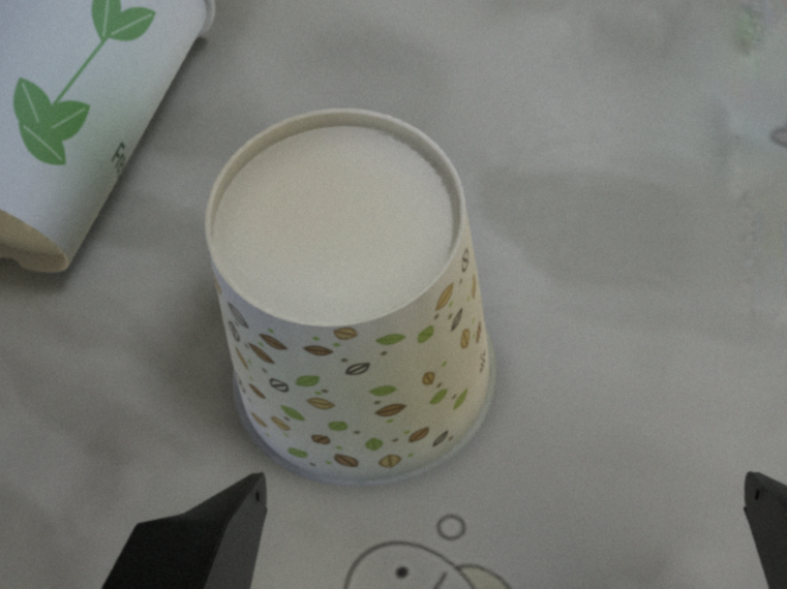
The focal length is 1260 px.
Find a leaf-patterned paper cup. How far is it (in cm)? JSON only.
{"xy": [332, 378], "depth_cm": 26.5}
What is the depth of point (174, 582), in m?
0.155
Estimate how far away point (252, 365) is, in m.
0.275
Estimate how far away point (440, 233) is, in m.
0.264
